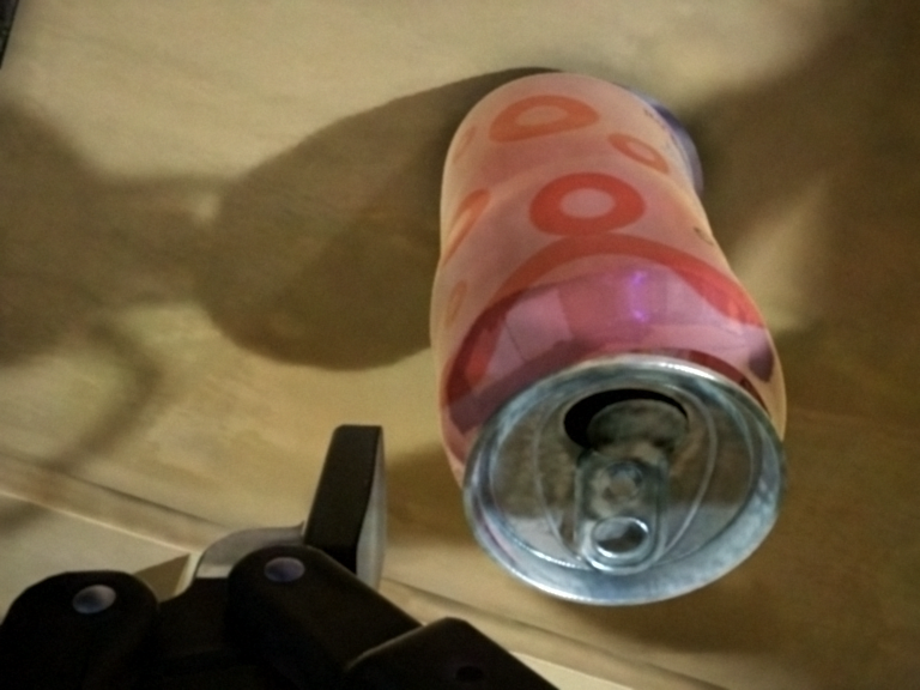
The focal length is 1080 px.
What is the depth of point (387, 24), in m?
0.259
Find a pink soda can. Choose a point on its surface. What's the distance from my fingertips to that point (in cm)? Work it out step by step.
Where the fingertips would meet: pixel (664, 449), depth ≈ 17.2 cm
Pink soda can: pixel (641, 415), depth ≈ 17.7 cm
Forward = object depth − fingertip depth = 17.7 − 17.2 = 0.5 cm
Right of the fingertips ≈ -0.3 cm
Down from the fingertips ≈ -0.5 cm
Total distance = √(forward² + right² + down²) = √(0.5² + (-0.3)² + (-0.5)²) = 0.8 cm
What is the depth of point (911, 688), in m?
0.390
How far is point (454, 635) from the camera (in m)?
0.096
